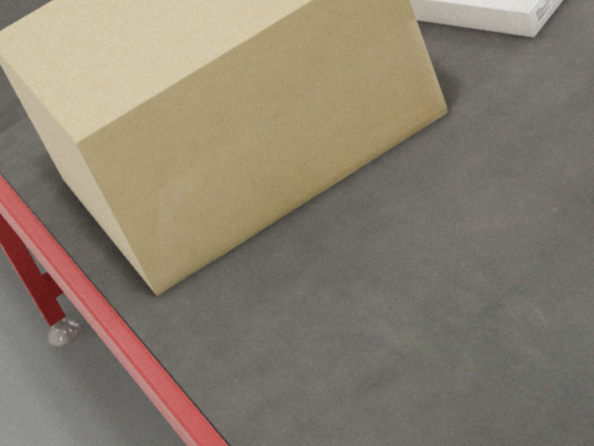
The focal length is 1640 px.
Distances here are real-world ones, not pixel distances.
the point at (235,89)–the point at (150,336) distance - 0.35 m
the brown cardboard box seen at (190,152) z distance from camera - 2.14 m
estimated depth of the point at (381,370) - 1.99 m
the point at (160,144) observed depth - 2.12 m
